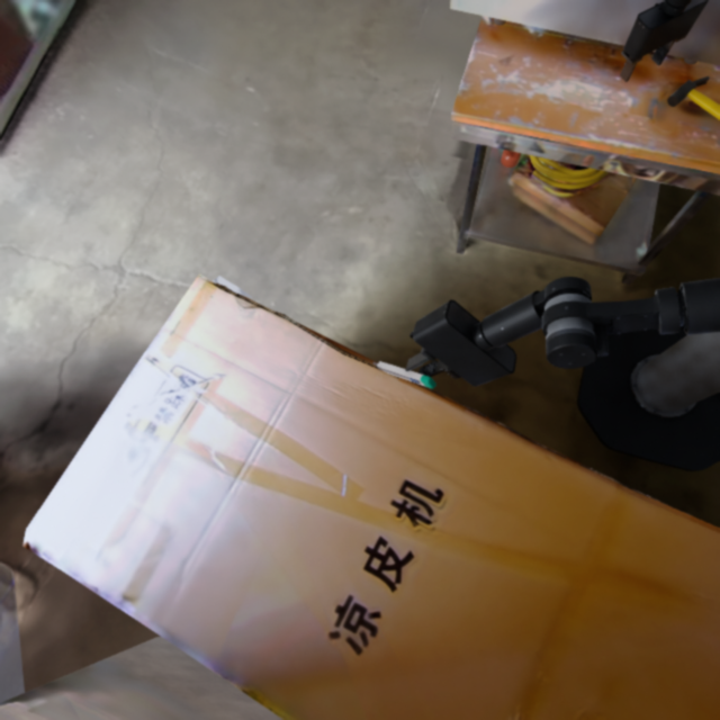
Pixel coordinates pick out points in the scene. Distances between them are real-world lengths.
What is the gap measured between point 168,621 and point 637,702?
72.6 cm

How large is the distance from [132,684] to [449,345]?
1.14 meters

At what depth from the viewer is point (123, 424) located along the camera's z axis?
978 mm

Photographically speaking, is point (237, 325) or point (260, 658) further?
point (237, 325)

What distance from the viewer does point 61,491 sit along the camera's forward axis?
949 mm

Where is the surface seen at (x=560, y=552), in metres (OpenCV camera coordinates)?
(0.320, 0.308, 0.858)

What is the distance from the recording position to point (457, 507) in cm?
89.1

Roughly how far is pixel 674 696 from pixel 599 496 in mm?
293

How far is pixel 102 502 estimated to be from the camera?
93.8 centimetres

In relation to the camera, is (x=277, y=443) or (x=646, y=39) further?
(x=646, y=39)

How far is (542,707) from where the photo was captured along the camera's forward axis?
79.5 cm

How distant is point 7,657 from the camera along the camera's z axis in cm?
163.8

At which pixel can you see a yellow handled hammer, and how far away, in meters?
(686,90), 1.258 meters

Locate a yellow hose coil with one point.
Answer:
[592,178]

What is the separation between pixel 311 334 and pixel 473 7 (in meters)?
0.97

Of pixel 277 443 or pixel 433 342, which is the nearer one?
pixel 433 342

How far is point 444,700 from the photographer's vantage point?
80.8cm

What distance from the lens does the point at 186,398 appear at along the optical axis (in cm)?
98.4

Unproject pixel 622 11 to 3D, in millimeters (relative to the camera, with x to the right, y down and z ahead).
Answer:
(595, -789, 1219)
